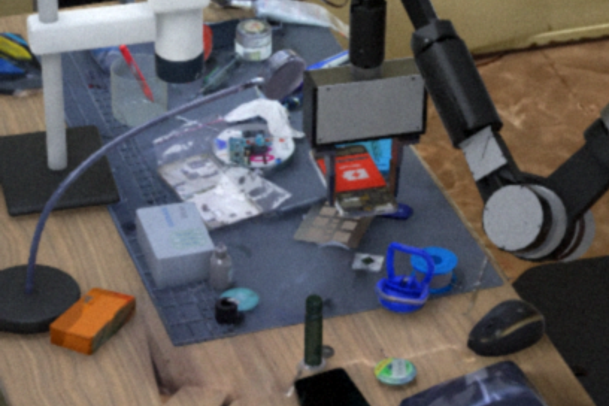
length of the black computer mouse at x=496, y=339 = 0.1 m
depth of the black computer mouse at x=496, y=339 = 2.9 m
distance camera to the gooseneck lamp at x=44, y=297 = 2.9 m
